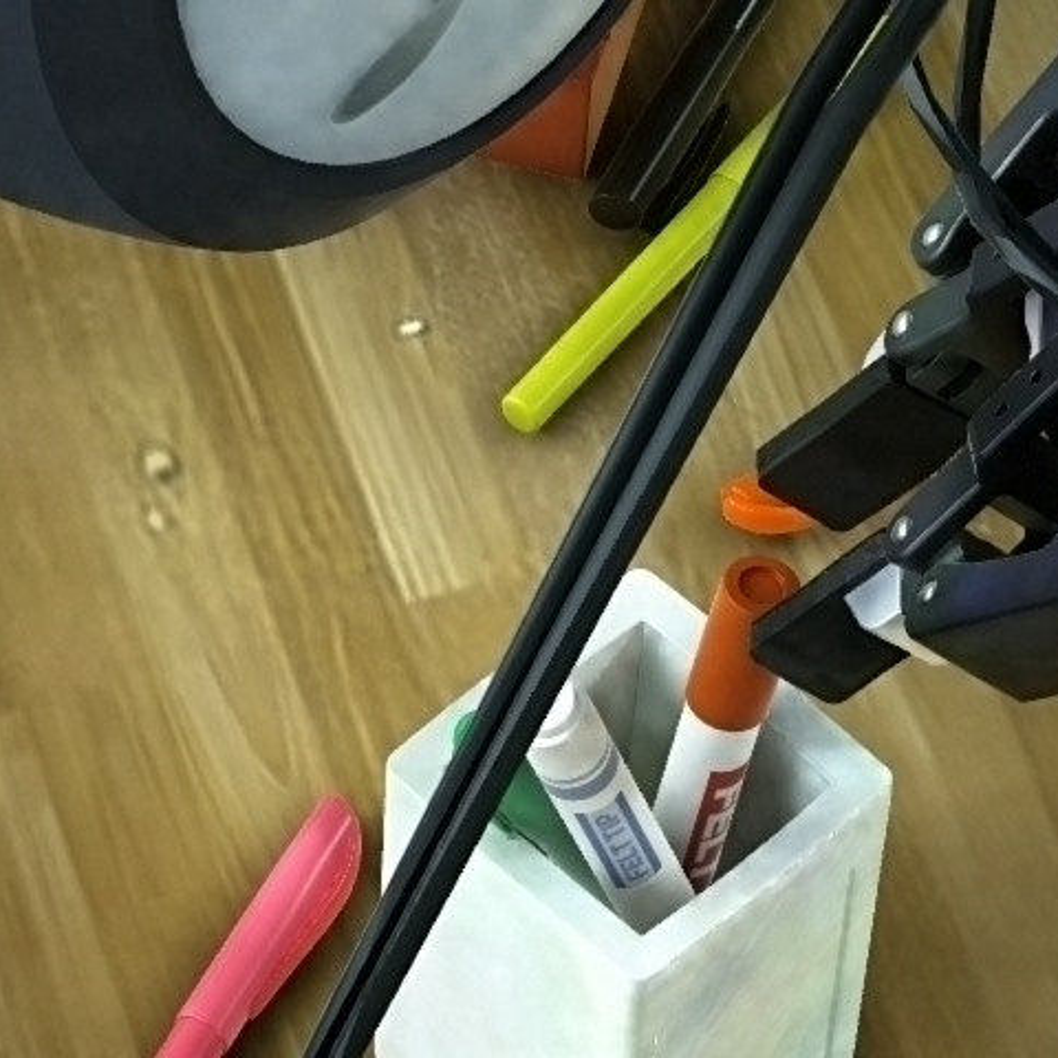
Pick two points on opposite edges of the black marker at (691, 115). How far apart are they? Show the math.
Physical size ~ 1.7 cm
Endpoints: (653, 92), (720, 132)
Size in pixels = sqrt((720 - 653)**2 + (132 - 92)**2) = 78 px
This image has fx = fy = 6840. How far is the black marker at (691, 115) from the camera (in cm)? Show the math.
Distance = focal length * physical size / size in pixels = 6840 * 1.7 / 78 = 149.1 cm
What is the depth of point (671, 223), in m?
1.44
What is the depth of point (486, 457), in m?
1.42
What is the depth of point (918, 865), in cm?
136.1
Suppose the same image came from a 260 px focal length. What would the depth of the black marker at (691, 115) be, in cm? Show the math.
Distance = focal length * physical size / size in pixels = 260 * 1.7 / 78 = 5.7 cm
